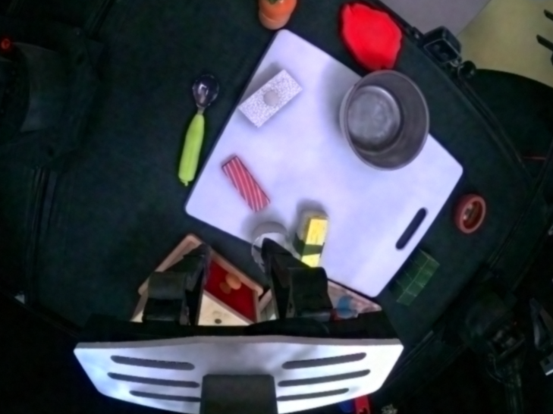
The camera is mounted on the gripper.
I want to know how far the toy egg sushi near <310, 235> is from the camera. Round it. around 0.35 m
How far off is the small metal biscuit cutter from whoever took this picture? Round it. around 0.37 m
left or right for the toy egg sushi near <310, 235> right
Determine whether the gripper is lined up with the small metal biscuit cutter to a tolerance of 0.03 m. Answer yes or no. no
How much approach distance remains between the fingertips and the metal bowl near <391, 103>? Round it. around 0.16 m
Verify: TCP axis passes within 0.05 m of the white rectangular block near <256, 103>. Answer yes or no. no
